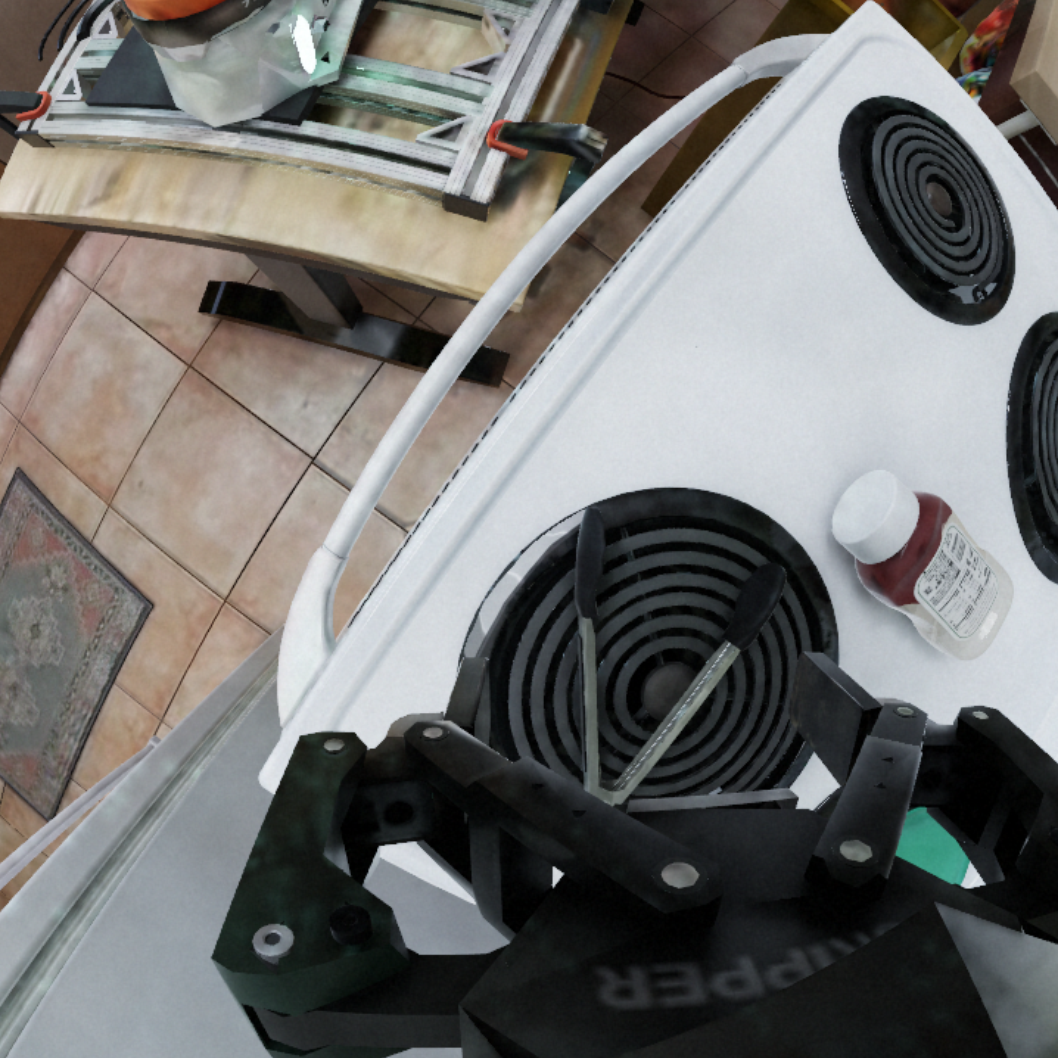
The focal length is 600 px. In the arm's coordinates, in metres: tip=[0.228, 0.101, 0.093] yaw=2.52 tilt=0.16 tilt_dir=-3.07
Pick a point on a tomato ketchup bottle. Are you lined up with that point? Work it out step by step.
Tomato ketchup bottle: pixel (968, 594)
Going straight down, the gripper lands at: (552, 574)
Gap right in the image ~ 0.259 m
Gap up in the image ~ -0.009 m
Image right, in the arm's axes = (cos(yaw), sin(yaw)) = (cos(2.52), sin(2.52)) = (-0.813, 0.582)
Image up, in the arm's axes = (-sin(yaw), cos(yaw)) = (-0.582, -0.813)
Move = gap right * image right + gap up * image up = 0.259 * (-0.813, 0.582) + (-0.009) * (-0.582, -0.813) = (-0.205, 0.158) m
Target = tip + move = (0.228, 0.101) + (-0.205, 0.158) = (0.023, 0.259) m
Distance to move = sqrt((-0.205)**2 + 0.158**2) = 0.259 m
Lined up (within 0.02 m)? 0.259 >= 0.02, so no
